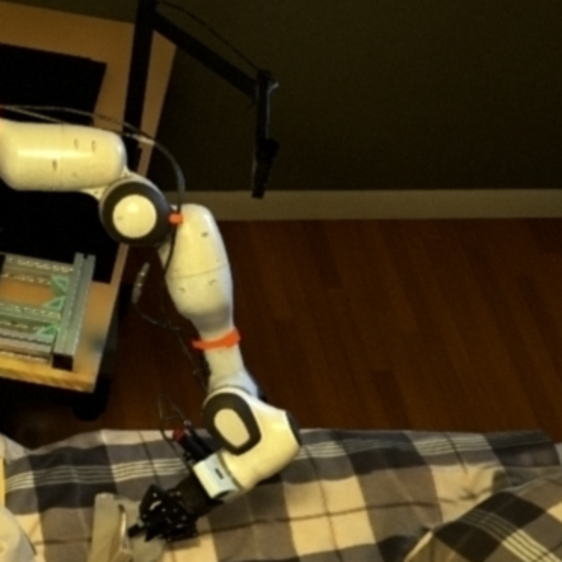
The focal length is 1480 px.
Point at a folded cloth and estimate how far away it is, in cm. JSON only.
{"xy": [117, 514], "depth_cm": 269.7}
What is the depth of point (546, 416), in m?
3.869
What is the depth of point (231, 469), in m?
2.557
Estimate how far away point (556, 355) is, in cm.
403.1
